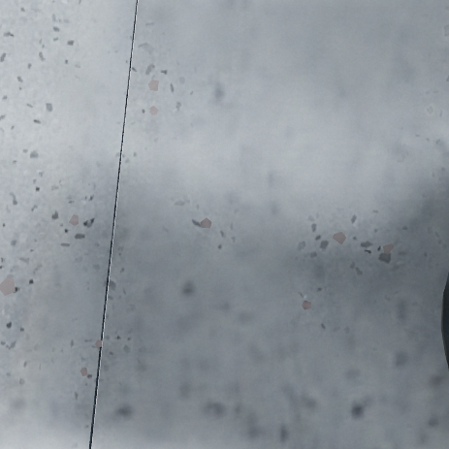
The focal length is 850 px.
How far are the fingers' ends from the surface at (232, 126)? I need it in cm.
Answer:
6.8 centimeters.
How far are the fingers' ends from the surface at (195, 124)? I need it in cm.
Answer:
6.7 centimeters.
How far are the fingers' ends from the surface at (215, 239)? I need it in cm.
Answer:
6.0 centimeters.
